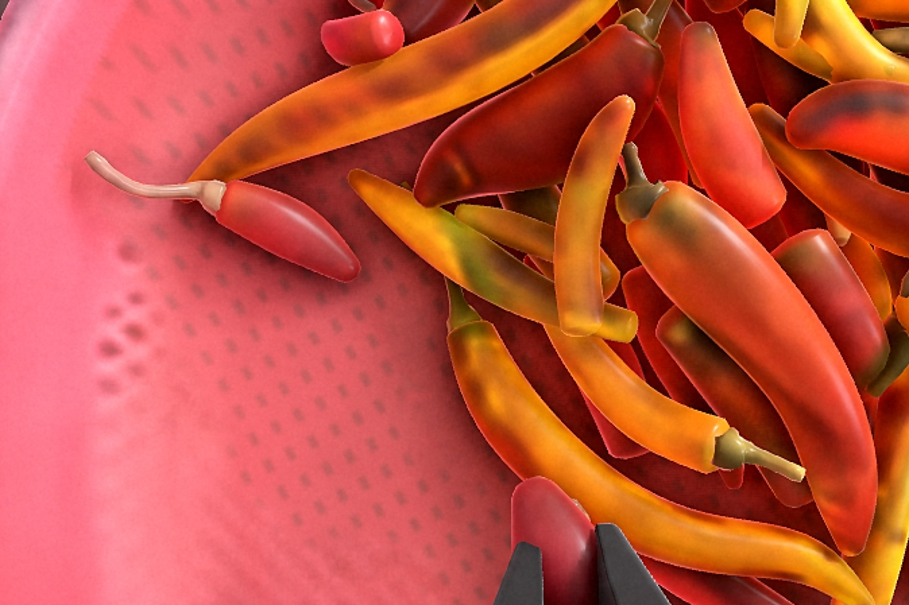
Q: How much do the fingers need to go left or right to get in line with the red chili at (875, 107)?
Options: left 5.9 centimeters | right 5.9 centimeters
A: right 5.9 centimeters
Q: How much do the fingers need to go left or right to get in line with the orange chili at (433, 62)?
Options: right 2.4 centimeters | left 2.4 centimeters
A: left 2.4 centimeters
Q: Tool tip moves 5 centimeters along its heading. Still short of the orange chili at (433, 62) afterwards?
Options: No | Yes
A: Yes
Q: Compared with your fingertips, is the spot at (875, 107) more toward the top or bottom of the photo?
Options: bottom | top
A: top
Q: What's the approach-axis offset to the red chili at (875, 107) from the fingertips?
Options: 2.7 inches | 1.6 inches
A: 2.7 inches
